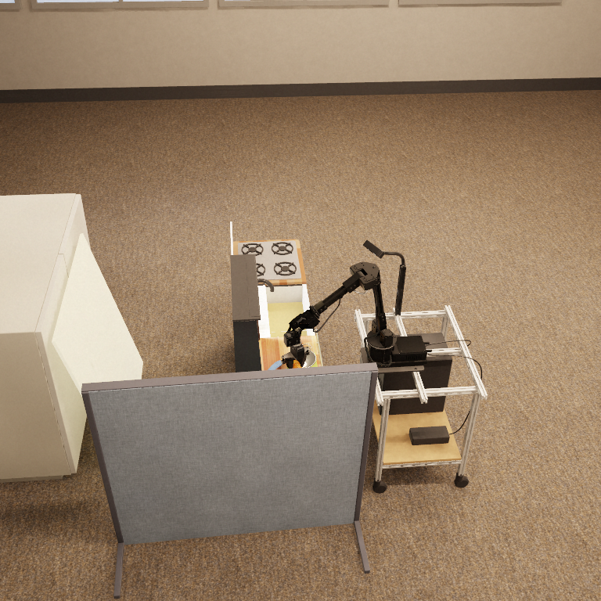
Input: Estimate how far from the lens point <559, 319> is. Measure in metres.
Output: Estimated at 3.61 m.
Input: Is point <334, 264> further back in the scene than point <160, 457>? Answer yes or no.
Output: Yes.
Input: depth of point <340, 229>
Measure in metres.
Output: 4.24 m, roughly.
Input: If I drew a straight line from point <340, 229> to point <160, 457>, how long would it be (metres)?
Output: It's about 2.24 m.
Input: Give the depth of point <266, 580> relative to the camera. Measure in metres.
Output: I'd say 2.46 m.
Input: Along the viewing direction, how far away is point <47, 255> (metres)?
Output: Around 2.69 m.
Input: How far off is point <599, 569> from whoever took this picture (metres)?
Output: I'd say 2.52 m.
